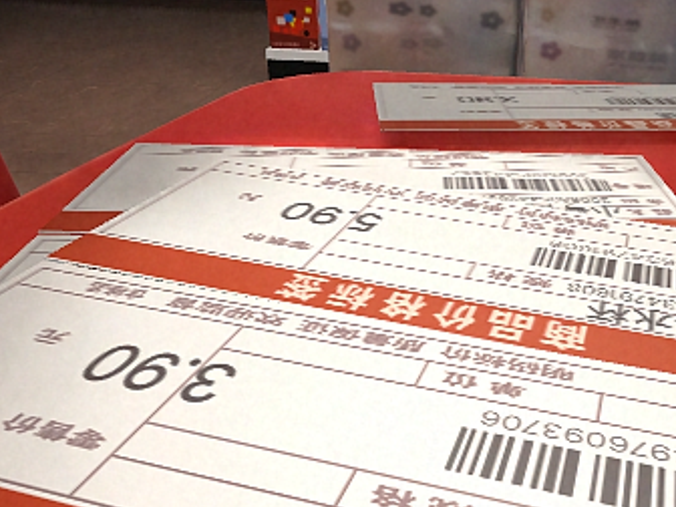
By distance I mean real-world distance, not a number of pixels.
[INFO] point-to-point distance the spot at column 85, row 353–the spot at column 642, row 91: 0.15 meters
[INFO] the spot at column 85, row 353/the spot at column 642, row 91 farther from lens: The spot at column 642, row 91
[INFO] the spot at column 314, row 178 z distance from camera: 0.12 meters
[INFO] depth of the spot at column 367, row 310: 0.08 meters
